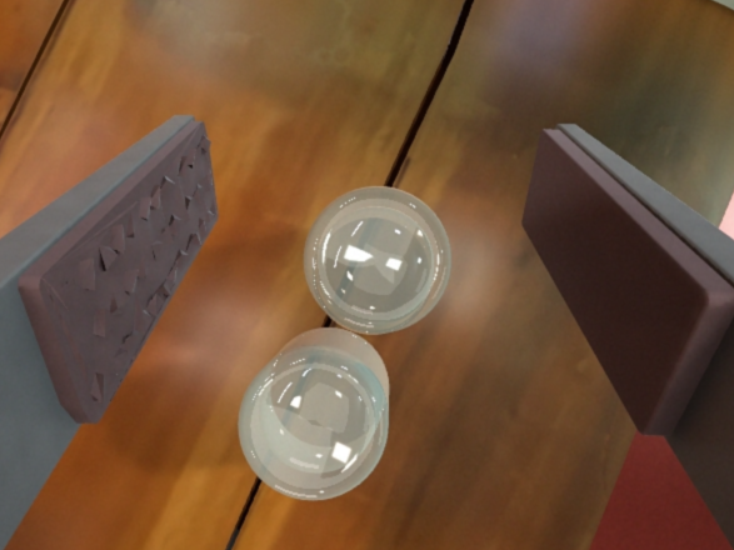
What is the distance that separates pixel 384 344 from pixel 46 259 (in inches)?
6.40

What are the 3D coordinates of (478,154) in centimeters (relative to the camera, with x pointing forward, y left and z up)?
(20.9, -4.6, 5.0)

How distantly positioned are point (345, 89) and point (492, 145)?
0.07 m

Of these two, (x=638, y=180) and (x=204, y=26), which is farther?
(x=204, y=26)

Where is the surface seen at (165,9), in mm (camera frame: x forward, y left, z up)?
(212, 84, 111)

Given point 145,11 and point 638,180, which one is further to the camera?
point 145,11

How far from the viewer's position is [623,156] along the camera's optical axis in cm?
21.0

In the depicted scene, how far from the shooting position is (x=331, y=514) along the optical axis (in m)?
0.20

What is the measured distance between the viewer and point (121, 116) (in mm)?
209

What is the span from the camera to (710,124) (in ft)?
0.69

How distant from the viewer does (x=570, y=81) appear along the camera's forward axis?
21.2cm

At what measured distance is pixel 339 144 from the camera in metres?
0.21

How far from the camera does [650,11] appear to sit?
8.42 inches

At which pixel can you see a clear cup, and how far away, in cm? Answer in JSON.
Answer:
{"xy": [385, 288], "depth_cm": 14.0}

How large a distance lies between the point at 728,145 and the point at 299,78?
7.13 inches

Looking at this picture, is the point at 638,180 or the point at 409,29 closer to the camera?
the point at 638,180

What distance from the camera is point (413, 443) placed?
20.1 centimetres

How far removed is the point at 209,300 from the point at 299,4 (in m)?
0.13
